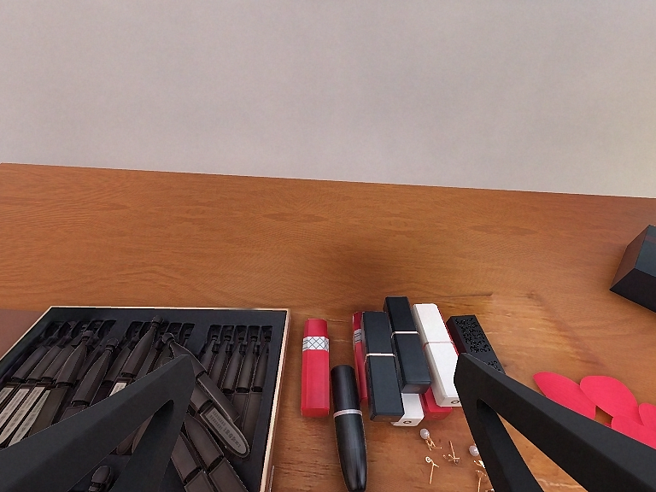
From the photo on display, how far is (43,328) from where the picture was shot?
0.226 meters

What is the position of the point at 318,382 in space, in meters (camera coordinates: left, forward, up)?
(0.009, 0.202, -0.104)

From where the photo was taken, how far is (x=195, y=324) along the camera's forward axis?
23.8 centimetres

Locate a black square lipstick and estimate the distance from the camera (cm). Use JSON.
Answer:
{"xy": [377, 395], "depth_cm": 18.0}

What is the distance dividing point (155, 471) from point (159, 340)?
174 millimetres

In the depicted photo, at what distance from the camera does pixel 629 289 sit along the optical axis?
30.6 cm

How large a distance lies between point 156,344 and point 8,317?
0.544 ft

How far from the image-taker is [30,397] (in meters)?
0.191

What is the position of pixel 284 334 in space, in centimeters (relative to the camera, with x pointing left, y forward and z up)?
(4.0, 23.5, -8.0)

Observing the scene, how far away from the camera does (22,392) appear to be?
19.2cm

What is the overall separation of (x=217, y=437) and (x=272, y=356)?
63 mm

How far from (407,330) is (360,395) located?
6.0 centimetres

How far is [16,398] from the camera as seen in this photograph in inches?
7.45

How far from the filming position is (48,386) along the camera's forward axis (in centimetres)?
19.7

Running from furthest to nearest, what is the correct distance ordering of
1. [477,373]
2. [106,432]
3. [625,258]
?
[625,258] → [477,373] → [106,432]

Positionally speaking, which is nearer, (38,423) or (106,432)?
(106,432)

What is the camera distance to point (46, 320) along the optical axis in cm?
23.1

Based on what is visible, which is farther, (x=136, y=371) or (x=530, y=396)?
(x=136, y=371)
